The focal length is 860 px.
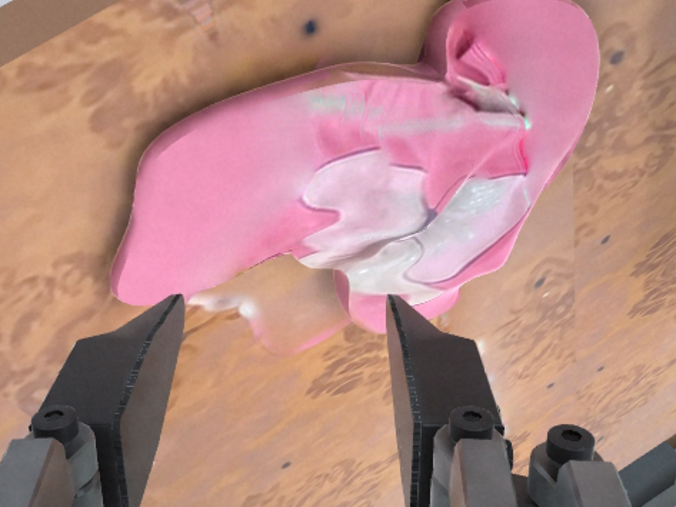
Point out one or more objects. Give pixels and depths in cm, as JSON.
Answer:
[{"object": "pink cloth", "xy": [342, 137], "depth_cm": 35.6}]

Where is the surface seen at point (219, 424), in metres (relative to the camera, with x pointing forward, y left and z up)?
(0.508, 0.070, -0.101)

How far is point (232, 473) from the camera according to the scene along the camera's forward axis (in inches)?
21.88

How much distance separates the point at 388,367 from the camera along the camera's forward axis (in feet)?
1.842

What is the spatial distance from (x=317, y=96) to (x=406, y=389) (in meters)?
0.222

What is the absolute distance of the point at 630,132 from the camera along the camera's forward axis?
51.0 cm

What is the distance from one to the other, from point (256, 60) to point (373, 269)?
0.130 metres

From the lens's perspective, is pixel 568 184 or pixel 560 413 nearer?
pixel 568 184

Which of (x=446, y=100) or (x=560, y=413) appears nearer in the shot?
(x=446, y=100)

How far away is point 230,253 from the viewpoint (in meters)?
0.373

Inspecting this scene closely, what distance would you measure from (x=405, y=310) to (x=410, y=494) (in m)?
0.046

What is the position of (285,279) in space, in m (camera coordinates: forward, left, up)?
(0.443, 0.027, -0.013)

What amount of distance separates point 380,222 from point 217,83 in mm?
97

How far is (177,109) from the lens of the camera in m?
0.335

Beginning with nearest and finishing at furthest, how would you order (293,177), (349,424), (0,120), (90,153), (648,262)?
(0,120), (90,153), (293,177), (349,424), (648,262)

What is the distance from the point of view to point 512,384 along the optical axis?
680 mm

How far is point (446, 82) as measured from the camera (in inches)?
14.49

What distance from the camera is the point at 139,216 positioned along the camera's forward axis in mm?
344
